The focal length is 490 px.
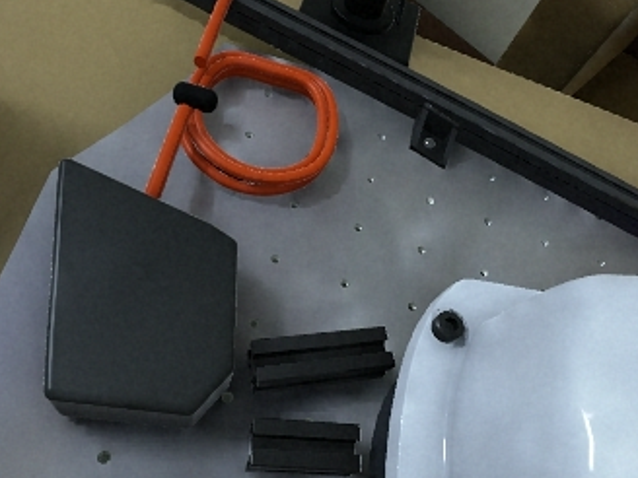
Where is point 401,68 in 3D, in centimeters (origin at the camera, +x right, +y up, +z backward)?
(5.4, 11.2, -35.0)

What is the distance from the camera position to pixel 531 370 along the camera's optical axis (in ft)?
0.525

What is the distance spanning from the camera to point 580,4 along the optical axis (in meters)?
0.691

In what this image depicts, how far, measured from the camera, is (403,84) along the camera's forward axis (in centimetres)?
34.2

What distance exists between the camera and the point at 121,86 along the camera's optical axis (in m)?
0.320

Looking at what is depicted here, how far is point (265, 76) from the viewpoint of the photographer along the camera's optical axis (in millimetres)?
332

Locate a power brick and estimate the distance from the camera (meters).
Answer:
(109, 337), 0.188 meters

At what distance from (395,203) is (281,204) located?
0.240 ft

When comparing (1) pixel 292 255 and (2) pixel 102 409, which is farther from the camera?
(1) pixel 292 255

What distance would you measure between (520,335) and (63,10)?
353 millimetres

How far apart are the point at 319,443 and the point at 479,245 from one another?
0.166m

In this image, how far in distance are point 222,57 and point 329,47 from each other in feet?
0.238

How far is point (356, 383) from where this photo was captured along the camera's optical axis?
0.775ft

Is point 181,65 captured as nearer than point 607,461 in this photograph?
No

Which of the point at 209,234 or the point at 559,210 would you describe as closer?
the point at 209,234

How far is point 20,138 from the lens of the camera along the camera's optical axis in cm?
27.9

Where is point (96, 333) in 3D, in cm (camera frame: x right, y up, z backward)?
(-8.9, -3.8, -18.8)

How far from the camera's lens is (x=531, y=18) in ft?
2.433
